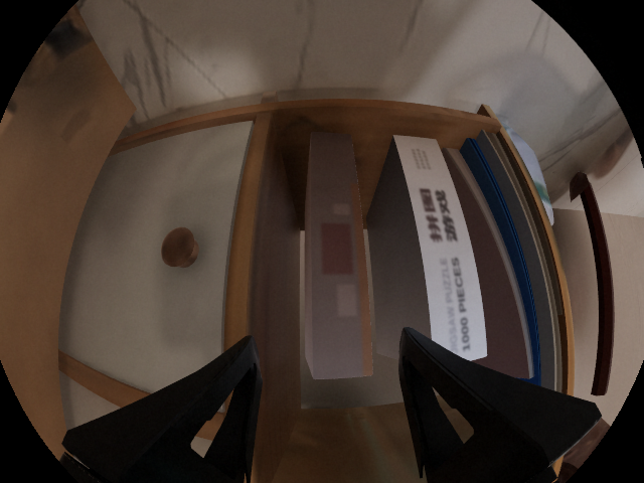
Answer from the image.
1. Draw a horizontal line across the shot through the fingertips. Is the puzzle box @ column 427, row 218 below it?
No.
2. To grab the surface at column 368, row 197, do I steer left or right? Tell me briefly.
Right for the surface at column 368, row 197.
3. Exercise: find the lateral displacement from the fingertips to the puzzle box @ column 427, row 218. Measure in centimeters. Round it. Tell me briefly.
Close to 8 cm to the right.
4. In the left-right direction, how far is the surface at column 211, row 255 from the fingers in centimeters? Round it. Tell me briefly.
Just about 7 cm to the left.
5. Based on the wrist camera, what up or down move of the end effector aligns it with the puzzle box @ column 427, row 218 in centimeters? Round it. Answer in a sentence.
The puzzle box @ column 427, row 218 is 3 cm up.
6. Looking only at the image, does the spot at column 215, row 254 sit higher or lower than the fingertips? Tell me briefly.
In the image, the spot at column 215, row 254 appears higher than the fingertips.
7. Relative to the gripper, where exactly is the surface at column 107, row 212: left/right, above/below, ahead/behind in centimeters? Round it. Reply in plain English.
Roughly 20 cm to the left, 4 cm up and 9 cm forward.
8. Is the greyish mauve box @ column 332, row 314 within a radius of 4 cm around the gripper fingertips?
No.
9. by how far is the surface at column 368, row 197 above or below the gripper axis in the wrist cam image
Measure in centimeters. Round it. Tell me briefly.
Should be 2 cm up.
